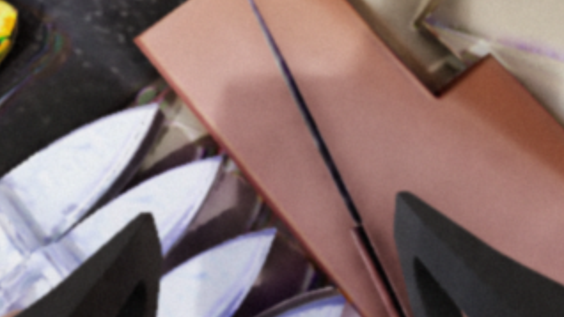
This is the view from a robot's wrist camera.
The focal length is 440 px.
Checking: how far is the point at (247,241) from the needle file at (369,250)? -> approximately 3.9 centimeters
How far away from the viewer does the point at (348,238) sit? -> approximately 14.7 centimeters
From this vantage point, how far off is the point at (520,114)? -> approximately 14.9 centimeters
